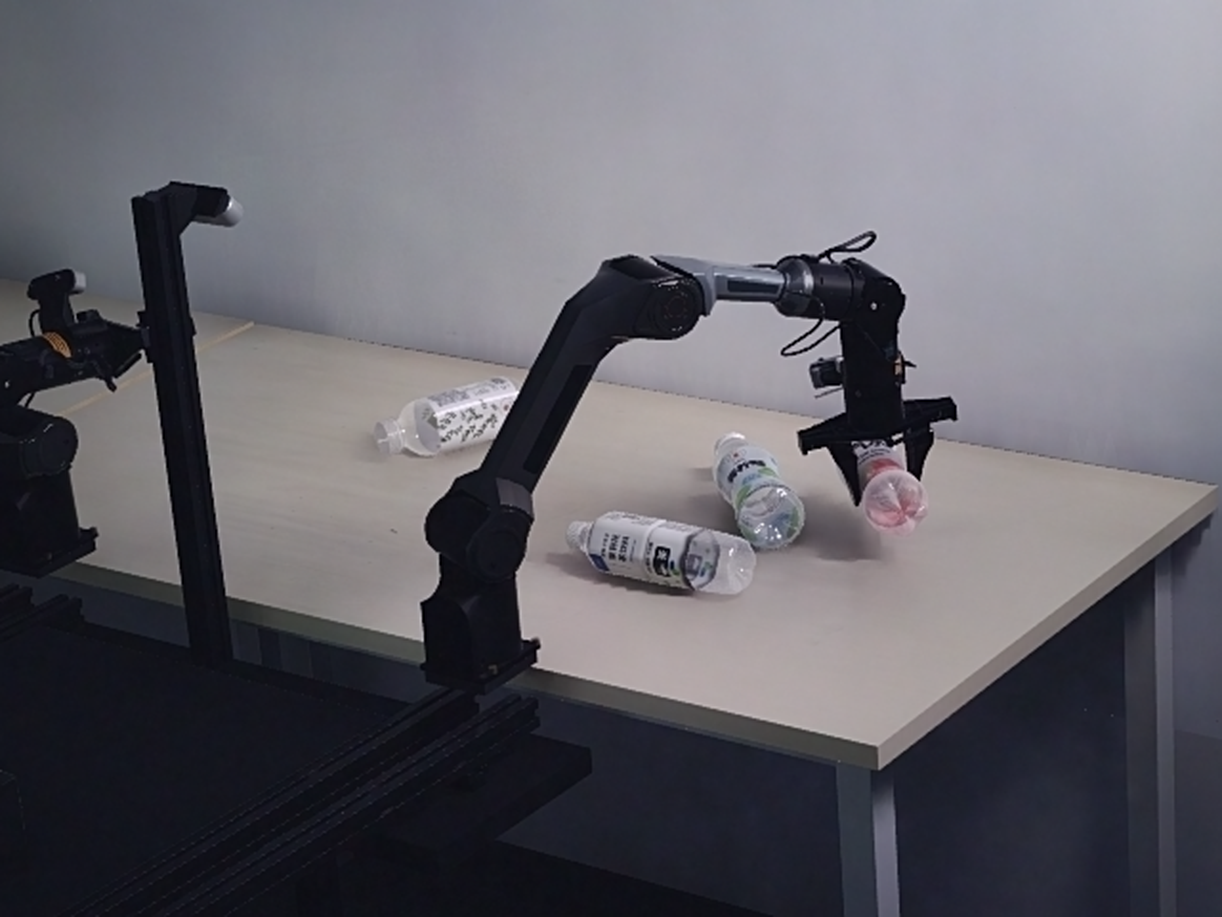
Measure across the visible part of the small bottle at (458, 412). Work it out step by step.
Actual size ≈ 6.7 cm
Edge pixels: (452, 389), (468, 445)
Apparent size = sqrt((468 - 452)^2 + (445 - 389)^2) = 58 px
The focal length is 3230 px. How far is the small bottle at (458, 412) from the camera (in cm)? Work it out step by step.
Depth = focal length * actual size / apparent size = 3230 * 6.7 / 58 = 373.1 cm
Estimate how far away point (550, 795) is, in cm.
306.9
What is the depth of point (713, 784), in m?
4.026
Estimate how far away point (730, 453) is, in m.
3.473
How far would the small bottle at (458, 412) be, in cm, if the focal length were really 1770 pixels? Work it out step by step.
Depth = focal length * actual size / apparent size = 1770 * 6.7 / 58 = 204.5 cm
